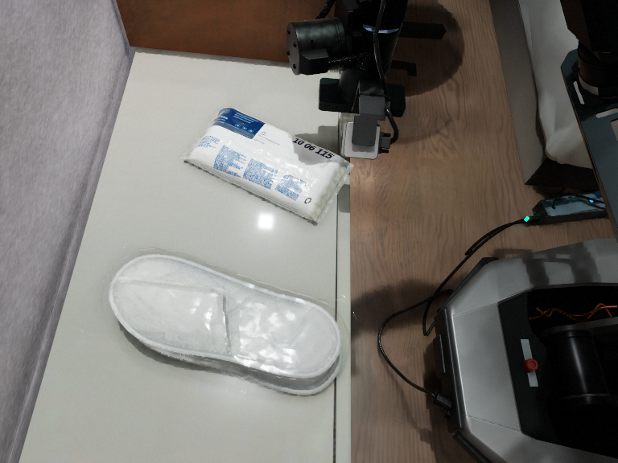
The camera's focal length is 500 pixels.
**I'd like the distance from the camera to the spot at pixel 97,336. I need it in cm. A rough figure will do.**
57

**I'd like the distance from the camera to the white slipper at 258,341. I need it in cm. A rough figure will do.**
55

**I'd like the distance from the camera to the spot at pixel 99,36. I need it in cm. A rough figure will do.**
68

